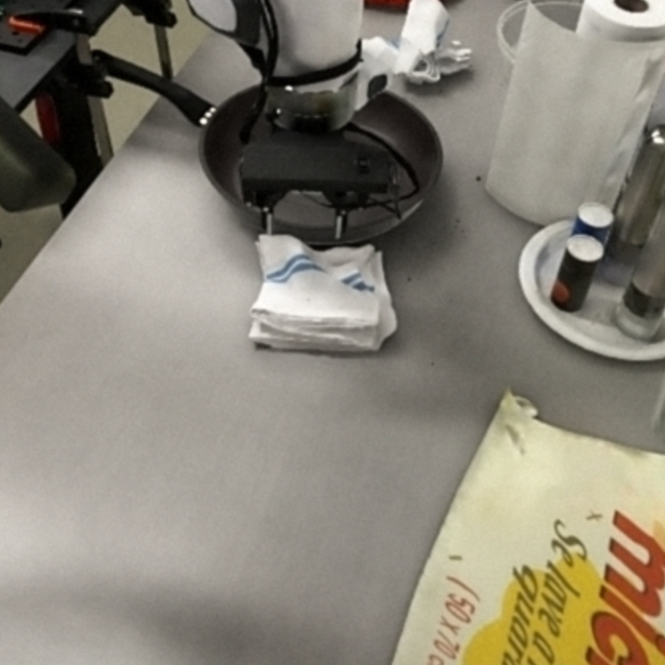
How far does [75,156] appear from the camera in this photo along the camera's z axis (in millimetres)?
1342

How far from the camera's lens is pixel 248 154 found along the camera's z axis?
2.553ft

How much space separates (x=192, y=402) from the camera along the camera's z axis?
927 mm

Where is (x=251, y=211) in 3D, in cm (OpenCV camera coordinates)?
(-9.5, -14.2, 102.9)

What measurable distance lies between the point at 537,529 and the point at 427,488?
111 mm

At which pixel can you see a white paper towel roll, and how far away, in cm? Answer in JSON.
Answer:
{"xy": [554, 108], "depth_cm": 98.5}

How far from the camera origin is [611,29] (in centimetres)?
93.9

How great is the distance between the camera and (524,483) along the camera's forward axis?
0.88 meters

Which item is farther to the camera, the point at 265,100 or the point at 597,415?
the point at 597,415

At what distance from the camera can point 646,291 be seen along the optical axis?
37.11 inches

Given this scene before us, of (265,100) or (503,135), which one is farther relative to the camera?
(503,135)

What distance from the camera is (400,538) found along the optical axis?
84.0 centimetres

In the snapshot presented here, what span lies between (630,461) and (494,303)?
0.24 m

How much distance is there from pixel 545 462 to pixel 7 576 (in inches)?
19.98

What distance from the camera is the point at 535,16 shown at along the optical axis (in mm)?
943

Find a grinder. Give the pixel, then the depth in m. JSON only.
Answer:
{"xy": [657, 283], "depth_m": 0.928}

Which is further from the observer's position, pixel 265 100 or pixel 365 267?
pixel 365 267

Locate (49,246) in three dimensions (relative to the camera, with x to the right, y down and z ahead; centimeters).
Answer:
(-33.2, -10.3, 105.7)

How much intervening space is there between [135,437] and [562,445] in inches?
16.92
